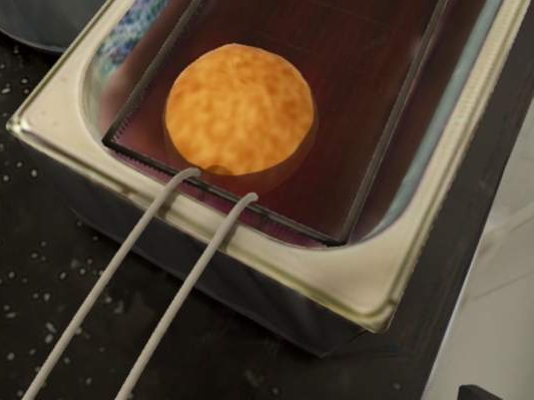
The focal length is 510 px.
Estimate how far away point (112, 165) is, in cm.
21.5
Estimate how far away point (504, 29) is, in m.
0.234
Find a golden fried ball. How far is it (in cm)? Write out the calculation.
Position in the image: (257, 127)
Edges: (173, 142), (302, 78)
Size in the image = sqrt((302 - 173)^2 + (142 - 78)^2) = 144 px
Real size: about 7.0 cm
Distance from the camera = focal length * real size / size in the image = 510 * 7.0 / 144 = 24.8 cm
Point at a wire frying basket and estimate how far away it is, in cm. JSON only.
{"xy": [132, 237], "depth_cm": 19.5}
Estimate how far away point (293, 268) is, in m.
0.194
